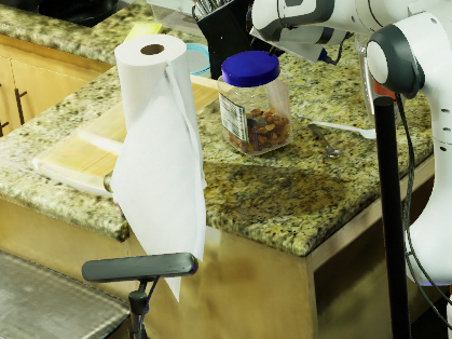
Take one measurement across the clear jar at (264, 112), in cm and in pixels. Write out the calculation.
Physical size ≈ 14.3 cm
Opposite edges: (221, 117), (291, 110)
Size in the image = √((291 - 221)² + (117 - 110)²) = 70 px
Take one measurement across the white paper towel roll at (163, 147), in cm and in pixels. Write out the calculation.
Physical size ≈ 15.4 cm
Opposite edges: (121, 146), (201, 148)
Size in the image = √((201 - 121)² + (148 - 146)²) = 80 px
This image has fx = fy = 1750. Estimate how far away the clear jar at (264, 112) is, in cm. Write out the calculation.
Depth = focal length · physical size / size in the image = 1750 · 14.3 / 70 = 357.5 cm
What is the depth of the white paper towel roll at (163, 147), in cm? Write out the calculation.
Depth = focal length · physical size / size in the image = 1750 · 15.4 / 80 = 336.9 cm
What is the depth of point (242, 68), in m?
3.433
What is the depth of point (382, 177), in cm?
224.6
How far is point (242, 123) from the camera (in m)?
3.443
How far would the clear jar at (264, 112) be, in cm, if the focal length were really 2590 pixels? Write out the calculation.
Depth = focal length · physical size / size in the image = 2590 · 14.3 / 70 = 529.1 cm
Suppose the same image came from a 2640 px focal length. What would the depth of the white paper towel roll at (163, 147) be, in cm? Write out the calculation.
Depth = focal length · physical size / size in the image = 2640 · 15.4 / 80 = 508.2 cm
